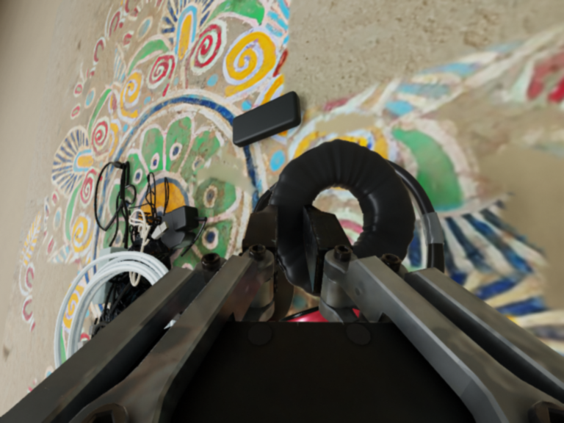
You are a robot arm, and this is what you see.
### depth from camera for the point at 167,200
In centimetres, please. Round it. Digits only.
37

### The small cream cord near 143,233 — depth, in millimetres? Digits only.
331

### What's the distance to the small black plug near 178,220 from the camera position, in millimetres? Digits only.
323

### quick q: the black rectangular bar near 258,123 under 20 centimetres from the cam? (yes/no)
no

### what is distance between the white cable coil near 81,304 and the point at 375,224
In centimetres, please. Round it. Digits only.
40

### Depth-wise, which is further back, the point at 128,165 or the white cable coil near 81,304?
point at 128,165

